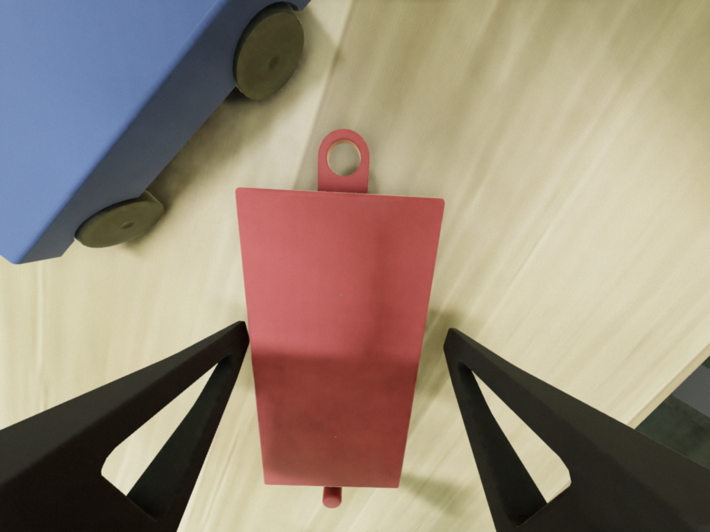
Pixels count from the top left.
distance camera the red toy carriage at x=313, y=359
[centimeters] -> About 9.1 cm.
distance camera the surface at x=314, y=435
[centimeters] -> About 10.3 cm.
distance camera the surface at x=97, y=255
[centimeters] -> About 12.4 cm.
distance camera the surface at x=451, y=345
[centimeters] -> About 10.3 cm.
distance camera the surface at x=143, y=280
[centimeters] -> About 12.9 cm.
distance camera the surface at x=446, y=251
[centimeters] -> About 12.5 cm.
